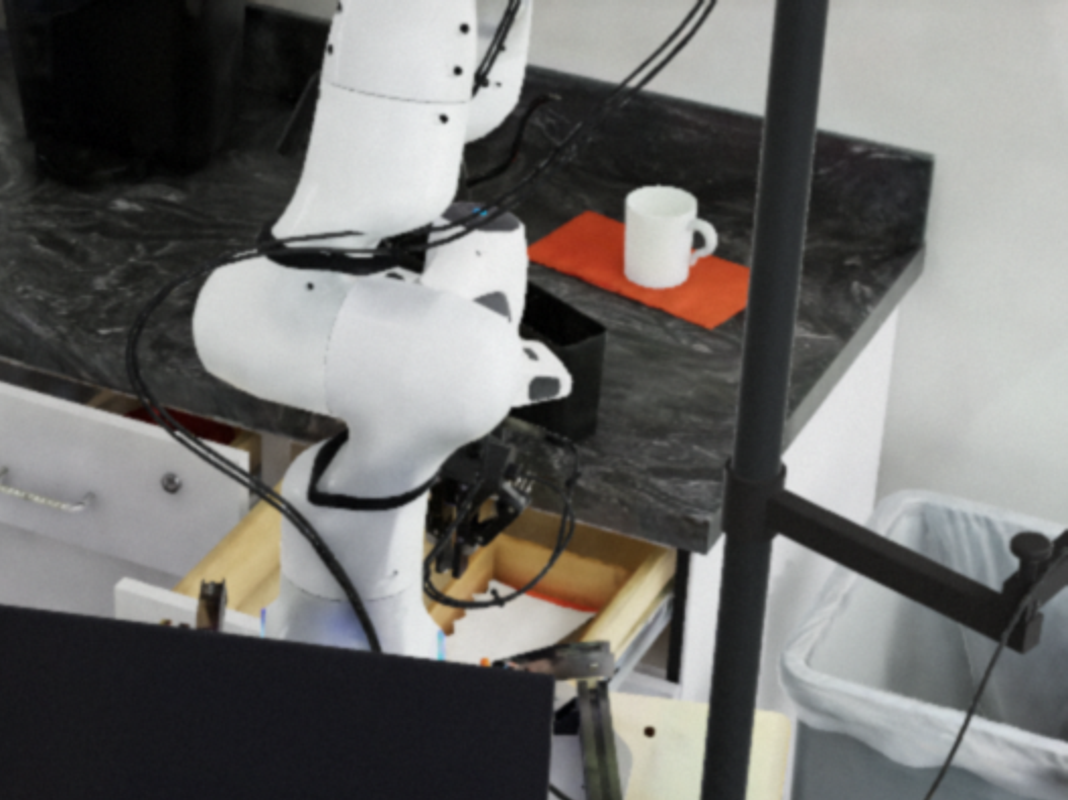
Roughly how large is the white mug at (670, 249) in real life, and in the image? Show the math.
Physical size: about 10.5 cm
Opposite edges: (670, 186), (670, 287)
Size in pixels = 287 - 186 = 101 px
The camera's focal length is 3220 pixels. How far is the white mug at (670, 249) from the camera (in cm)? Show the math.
Distance from the camera = focal length * physical size / size in pixels = 3220 * 10.5 / 101 = 334.8 cm
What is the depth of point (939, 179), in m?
3.349
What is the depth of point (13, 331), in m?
3.227
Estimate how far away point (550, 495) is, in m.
3.010
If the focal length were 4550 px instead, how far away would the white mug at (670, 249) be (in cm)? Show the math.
Distance from the camera = focal length * physical size / size in pixels = 4550 * 10.5 / 101 = 473.0 cm
